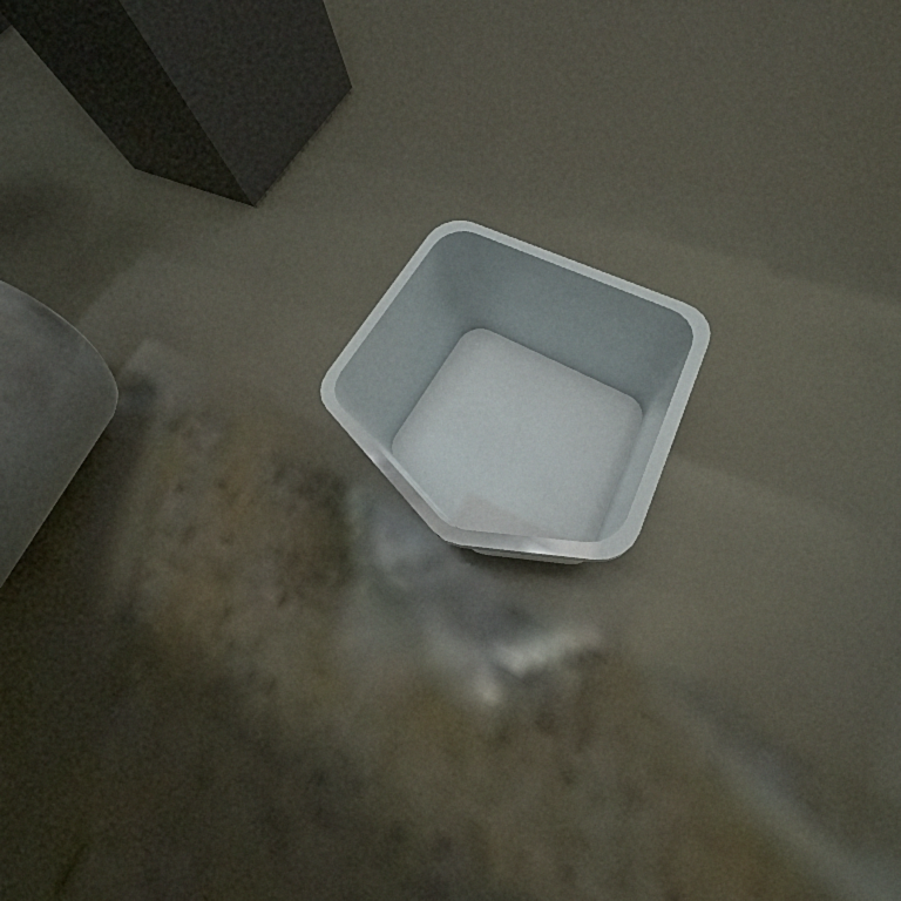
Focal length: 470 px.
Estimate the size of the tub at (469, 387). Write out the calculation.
Physical size ≈ 13.5 cm
Edges: (351, 341), (665, 461)
Size in pixels = √((665 - 351)² + (461 - 341)²) = 336 px
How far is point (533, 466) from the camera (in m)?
0.240
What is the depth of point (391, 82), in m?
0.387
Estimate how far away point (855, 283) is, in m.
0.252
